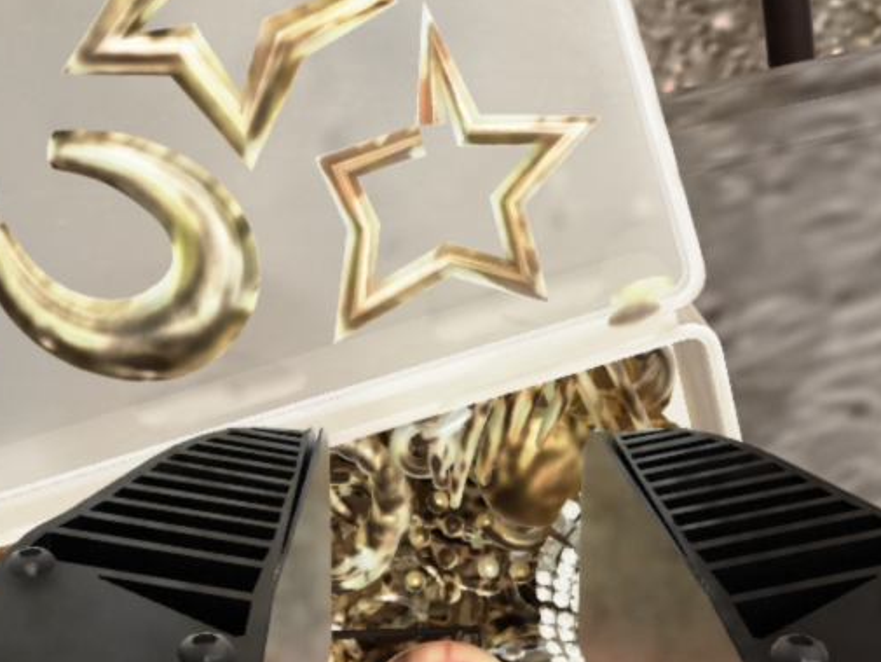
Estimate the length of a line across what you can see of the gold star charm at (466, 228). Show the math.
Physical span ≈ 2.9 cm
Endpoints: (342, 148), (542, 278)
Span in pixels = √((542 − 342)² + (278 − 148)²) = 239 px
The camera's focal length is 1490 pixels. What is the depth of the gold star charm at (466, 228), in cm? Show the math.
Distance = focal length × physical span / span in pixels = 1490 × 2.9 / 239 = 18.1 cm
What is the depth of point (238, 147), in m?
0.176
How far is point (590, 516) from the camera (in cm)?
15.4
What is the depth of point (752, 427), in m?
0.217
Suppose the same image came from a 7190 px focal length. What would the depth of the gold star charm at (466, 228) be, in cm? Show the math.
Distance = focal length × physical span / span in pixels = 7190 × 2.9 / 239 = 87.2 cm
